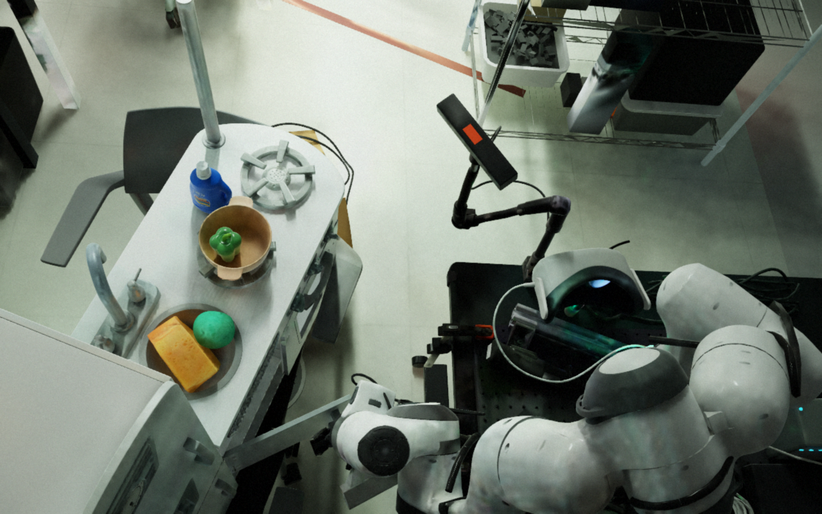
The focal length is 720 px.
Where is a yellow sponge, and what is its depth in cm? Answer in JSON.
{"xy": [182, 361], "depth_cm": 113.4}
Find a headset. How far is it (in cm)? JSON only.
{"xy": [589, 279], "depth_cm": 130.8}
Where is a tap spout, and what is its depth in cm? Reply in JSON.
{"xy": [96, 271], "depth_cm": 105.4}
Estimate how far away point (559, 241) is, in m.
2.433
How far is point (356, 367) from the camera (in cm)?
213.3
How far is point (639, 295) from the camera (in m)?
1.322
